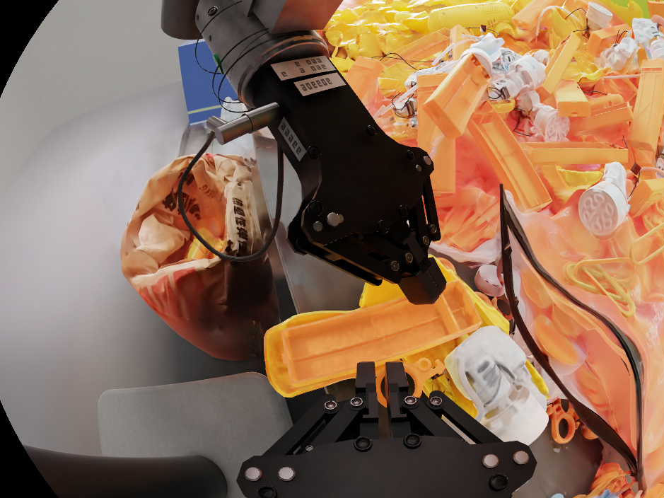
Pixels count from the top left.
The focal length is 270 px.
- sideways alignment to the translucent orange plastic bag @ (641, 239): right 19.2 centimeters
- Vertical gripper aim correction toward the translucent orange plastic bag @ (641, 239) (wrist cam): up
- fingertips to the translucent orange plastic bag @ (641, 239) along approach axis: 1.1 centimeters
